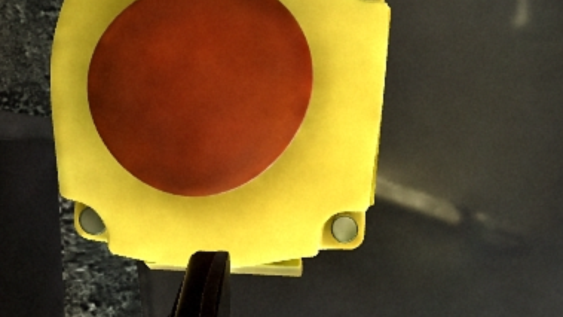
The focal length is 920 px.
Judge whether the emergency stop button seen at (x=262, y=167) lies more than 42 centimetres away from the camera. Reply YES or NO.
NO
I wonder if the point at (x=320, y=104) is further away from the camera than the point at (x=453, y=235). Reply YES or NO.
NO
Tell me: the point at (x=280, y=63) or the point at (x=278, y=226), which is nearer the camera?
The point at (x=280, y=63)
For the point at (x=228, y=57) and the point at (x=98, y=170), which is farther from the camera?
The point at (x=98, y=170)
Estimate the distance from the camera to the point at (x=281, y=91). Spell it out.
Seventeen centimetres
